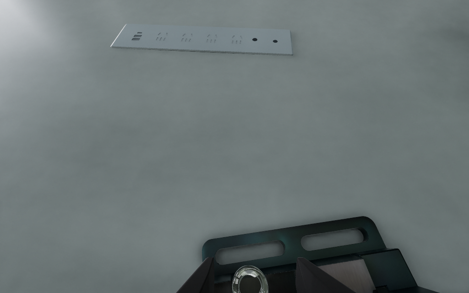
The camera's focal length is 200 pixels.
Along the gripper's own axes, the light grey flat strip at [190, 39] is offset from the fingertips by 82 mm left, 191 mm up and 279 mm forward.
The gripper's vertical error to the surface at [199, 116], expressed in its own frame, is 64 mm up.
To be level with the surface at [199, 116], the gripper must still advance 174 mm.
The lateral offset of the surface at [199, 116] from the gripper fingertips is 52 mm left.
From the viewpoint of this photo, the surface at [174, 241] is 175 mm away.
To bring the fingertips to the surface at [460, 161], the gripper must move 234 mm right, 17 mm up and 130 mm forward.
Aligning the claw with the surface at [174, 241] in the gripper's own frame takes 62 mm left and 44 mm down.
